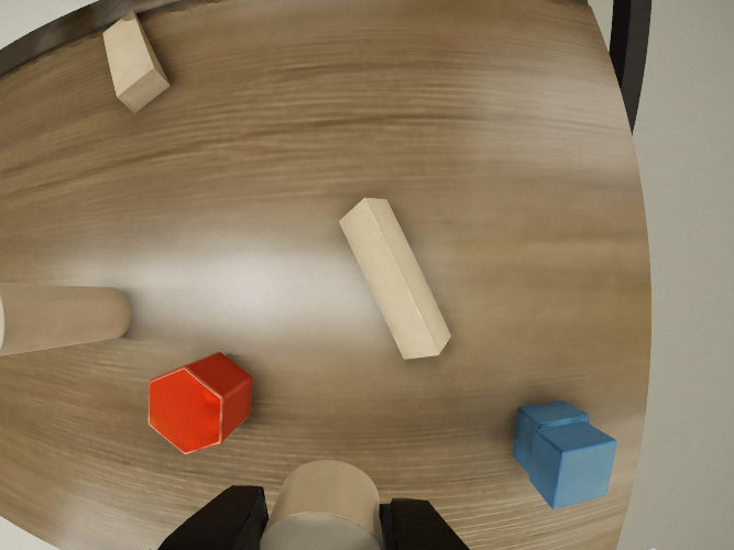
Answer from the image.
Operator: In the actual world, the red hexagonal block located at (205, 395) is how far from the blue cube located at (569, 459) in cm? No need to be exact.
Robot: 15
Operator: Given the wooden triangular prism located at (402, 299) and the blue cube located at (569, 459), return the one closer to the camera.
Robot: blue cube
Operator: What's the depth to the red hexagonal block located at (205, 395) in cm? No need to be exact.
Robot: 14
Operator: Find the distance between the wooden triangular prism located at (402, 299) and the wooden block located at (137, 91). (Unit: cm) No need to be exact.
Robot: 19
Operator: Determine whether the wooden block located at (137, 91) is located at a distance greater than 7.3 cm from the camera.
Robot: Yes
Operator: What's the distance to the tall wooden cylinder located at (41, 316) from the camera position in cm? No need to be exact.
Robot: 11
Operator: How far off is the tall wooden cylinder located at (41, 316) from the spot at (556, 249) in cm? No need to be exact.
Robot: 25
Operator: Say the depth of the spot at (350, 201). (Unit: cm) No need to be exact.
Robot: 18
